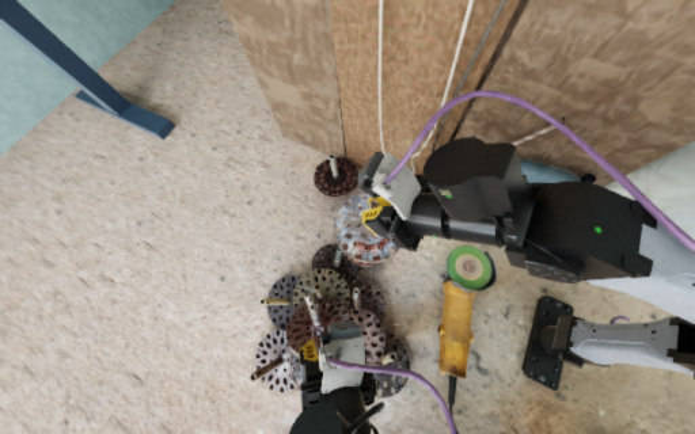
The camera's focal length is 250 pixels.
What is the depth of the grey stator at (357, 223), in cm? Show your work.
Physical span ≈ 13.8 cm
Opposite edges: (347, 199), (375, 263)
Apparent span = sqrt((375 - 347)^2 + (263 - 199)^2) = 70 px
Distance = focal length * physical span / apparent span = 250 * 13.8 / 70 = 49.3 cm
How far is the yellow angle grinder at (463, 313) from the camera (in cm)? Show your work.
Physical span ≈ 29.2 cm
Opposite edges: (453, 376), (475, 248)
Apparent span = sqrt((475 - 453)^2 + (376 - 248)^2) = 130 px
Distance = focal length * physical span / apparent span = 250 * 29.2 / 130 = 56.2 cm
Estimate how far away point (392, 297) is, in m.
0.671
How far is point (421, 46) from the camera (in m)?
0.385
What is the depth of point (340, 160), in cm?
79.2
